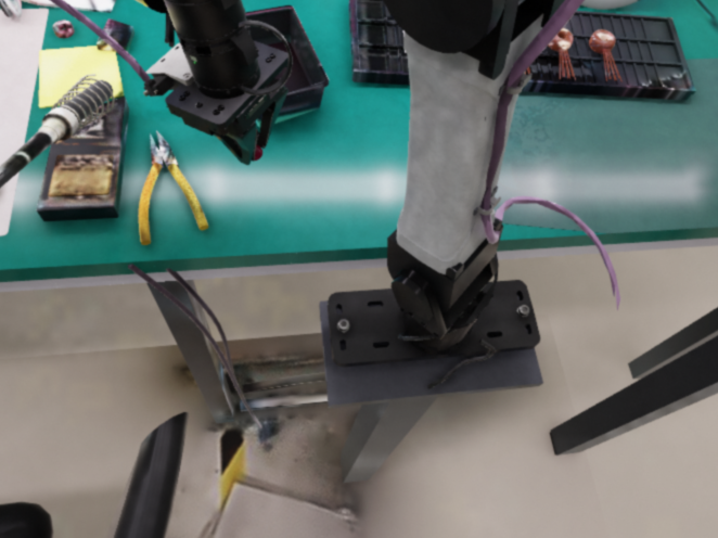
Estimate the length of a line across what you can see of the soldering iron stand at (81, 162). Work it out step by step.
Real span ≈ 15.3 cm
Edges: (76, 219), (91, 75)
Span in pixels = √((91 − 76)² + (219 − 75)²) = 145 px
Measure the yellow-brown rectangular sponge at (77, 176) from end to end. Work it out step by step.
Real span ≈ 5.7 cm
Edges: (52, 176), (111, 176)
Span in pixels = 111 − 52 = 59 px
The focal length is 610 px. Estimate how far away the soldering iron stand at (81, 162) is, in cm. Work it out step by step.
Depth = focal length × real span ÷ span in pixels = 610 × 15.3 ÷ 145 = 64.4 cm
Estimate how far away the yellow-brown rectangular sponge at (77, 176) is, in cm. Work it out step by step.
Depth = focal length × real span ÷ span in pixels = 610 × 5.7 ÷ 59 = 58.9 cm
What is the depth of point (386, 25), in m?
0.807
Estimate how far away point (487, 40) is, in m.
0.276
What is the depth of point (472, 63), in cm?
29.1
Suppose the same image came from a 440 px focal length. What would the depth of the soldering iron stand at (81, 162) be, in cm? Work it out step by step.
Depth = focal length × real span ÷ span in pixels = 440 × 15.3 ÷ 145 = 46.4 cm
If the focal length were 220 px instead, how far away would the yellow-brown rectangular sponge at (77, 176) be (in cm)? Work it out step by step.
Depth = focal length × real span ÷ span in pixels = 220 × 5.7 ÷ 59 = 21.3 cm
